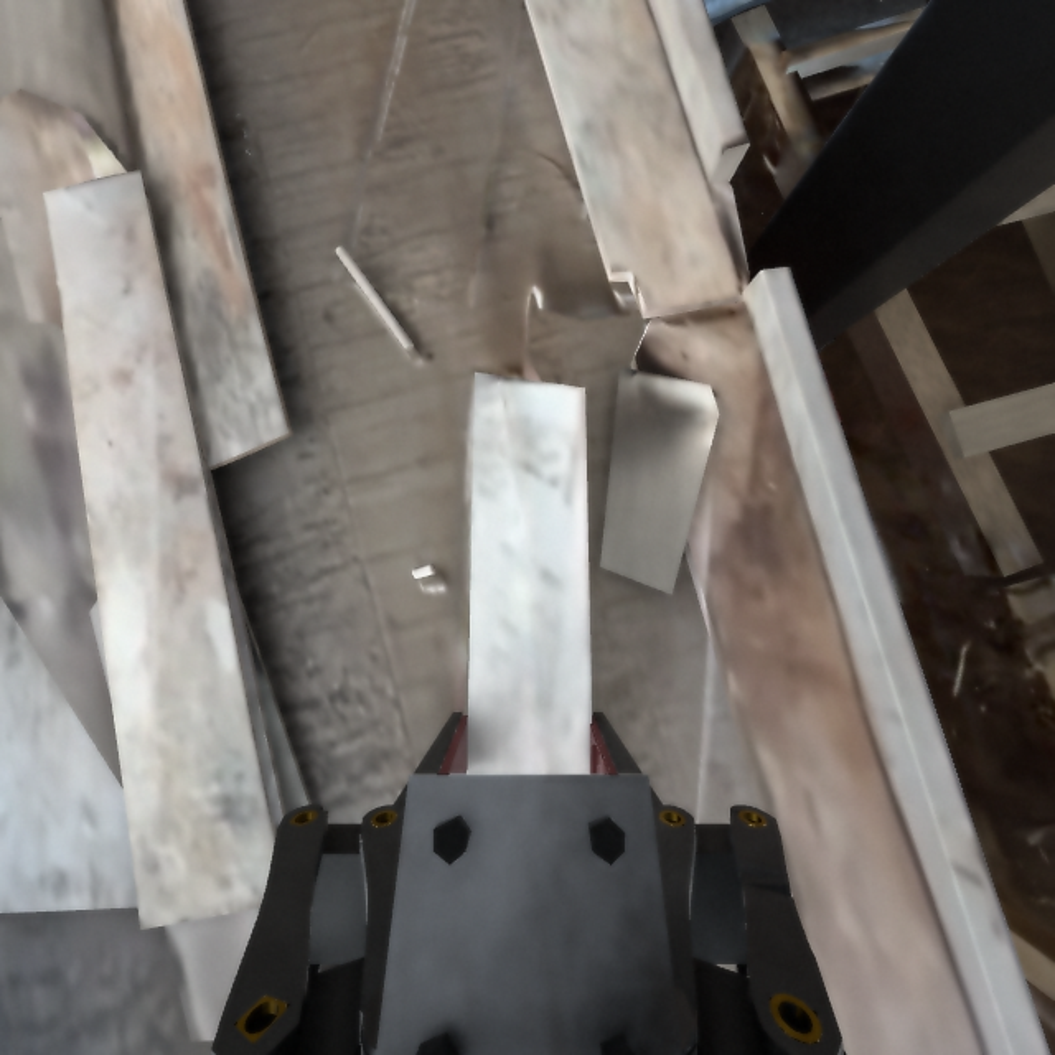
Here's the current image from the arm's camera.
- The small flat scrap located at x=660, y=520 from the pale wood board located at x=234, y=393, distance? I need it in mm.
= 222
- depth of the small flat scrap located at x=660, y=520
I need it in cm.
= 20
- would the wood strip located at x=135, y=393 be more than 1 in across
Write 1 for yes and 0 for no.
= 1
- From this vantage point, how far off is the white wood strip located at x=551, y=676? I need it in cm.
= 17
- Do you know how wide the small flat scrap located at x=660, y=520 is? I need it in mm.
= 43
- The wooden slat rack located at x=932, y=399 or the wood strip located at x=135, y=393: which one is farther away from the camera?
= wooden slat rack
